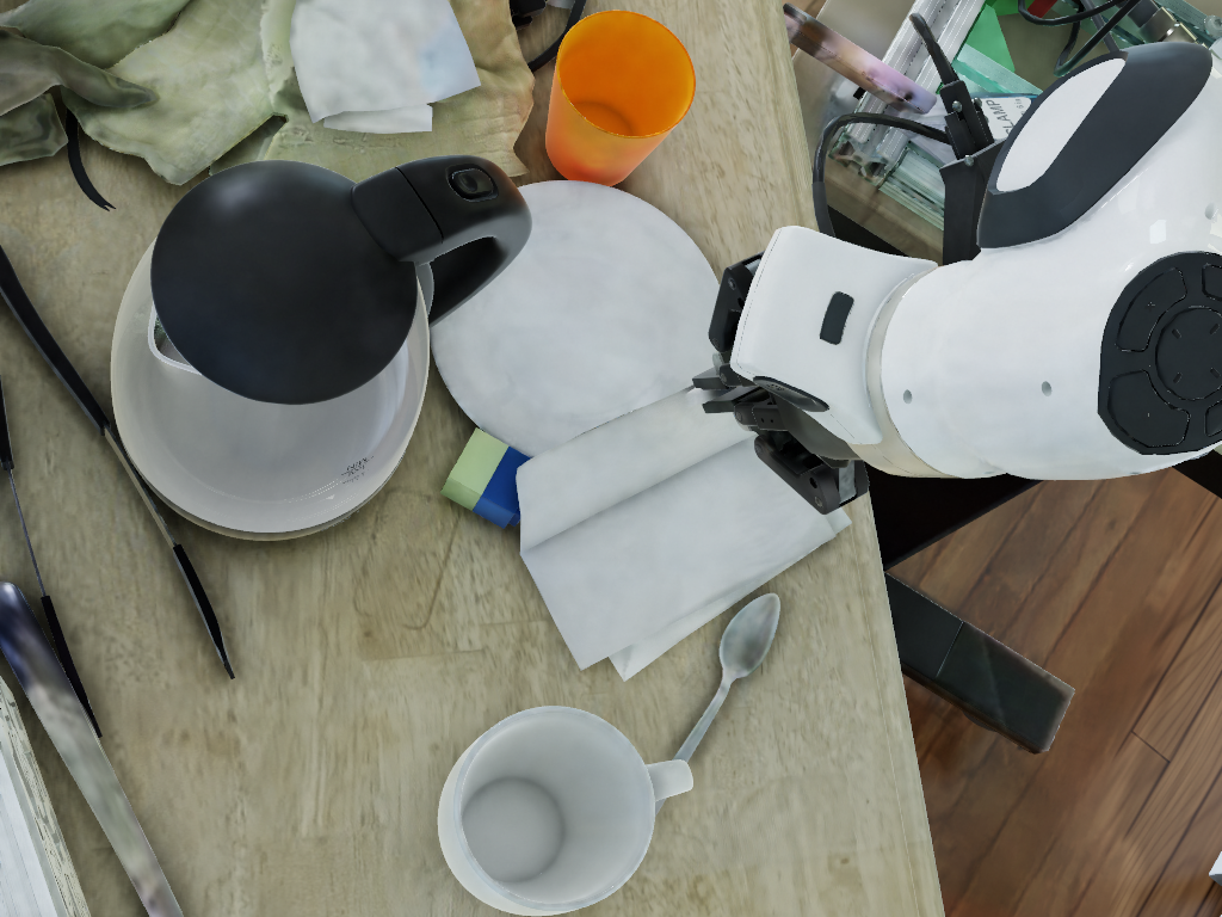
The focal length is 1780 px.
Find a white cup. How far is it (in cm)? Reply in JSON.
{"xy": [590, 793], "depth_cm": 89.4}
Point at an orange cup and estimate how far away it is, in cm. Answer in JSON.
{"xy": [640, 63], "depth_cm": 100.8}
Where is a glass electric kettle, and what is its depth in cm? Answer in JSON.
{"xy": [258, 338], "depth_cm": 74.9}
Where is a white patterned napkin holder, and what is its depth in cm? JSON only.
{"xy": [18, 737], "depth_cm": 79.5}
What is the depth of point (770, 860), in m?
0.94
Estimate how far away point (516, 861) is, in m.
0.91
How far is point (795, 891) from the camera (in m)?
0.94
